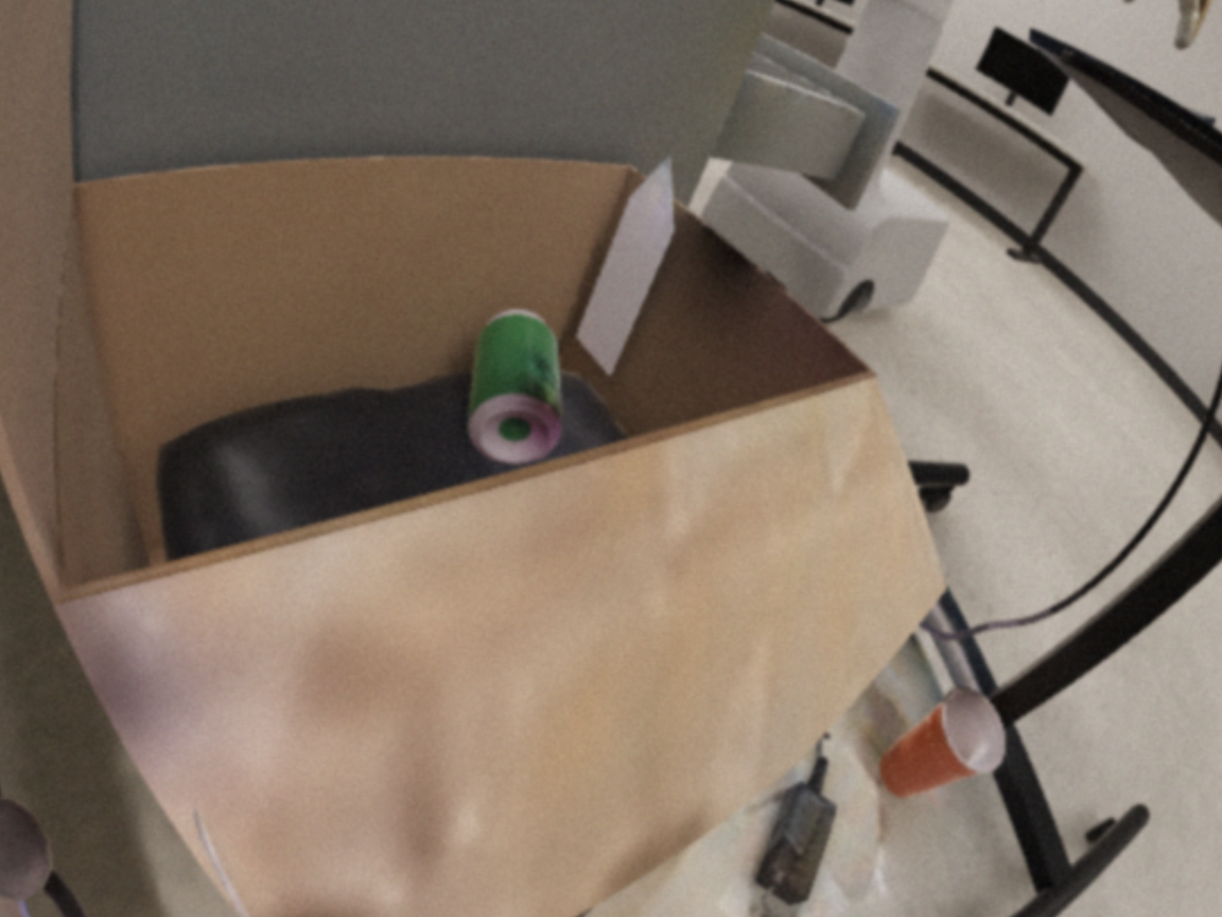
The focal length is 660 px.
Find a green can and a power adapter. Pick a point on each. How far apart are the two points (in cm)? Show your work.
Green can: pixel (522, 342), depth: about 47.8 cm
Power adapter: pixel (789, 884), depth: about 44.2 cm
Offset across the image: about 50.5 cm
Depth offset = 47.8 - 44.2 = 3.6 cm
Distance = sqrt(offset across the image^2 + depth offset^2) = sqrt(50.5^2 + 3.6^2) = 50.6 cm
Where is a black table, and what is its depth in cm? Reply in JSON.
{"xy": [1062, 884], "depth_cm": 40.1}
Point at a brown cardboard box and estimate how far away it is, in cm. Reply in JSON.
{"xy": [400, 782], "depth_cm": 18.4}
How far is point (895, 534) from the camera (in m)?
0.33
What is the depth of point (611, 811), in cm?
21.4
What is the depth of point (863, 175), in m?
0.71
